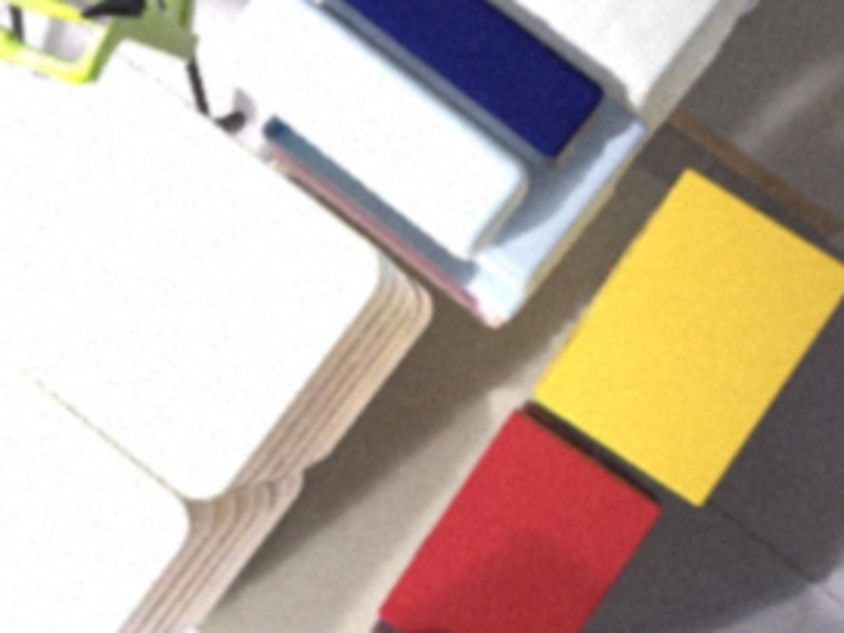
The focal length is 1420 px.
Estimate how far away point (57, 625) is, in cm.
163.7
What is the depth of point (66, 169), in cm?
164.0
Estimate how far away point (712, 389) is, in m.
1.542
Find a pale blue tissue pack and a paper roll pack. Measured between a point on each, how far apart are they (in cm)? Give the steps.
Pale blue tissue pack: at (420, 147), depth ≈ 150.7 cm
Paper roll pack: at (169, 209), depth ≈ 162.4 cm
Gap across the image ≈ 28.6 cm
Depth gap = 162.4 − 150.7 = 11.7 cm
Distance = √(gap across the image² + depth gap²) = √(28.6² + 11.7²) = 30.9 cm
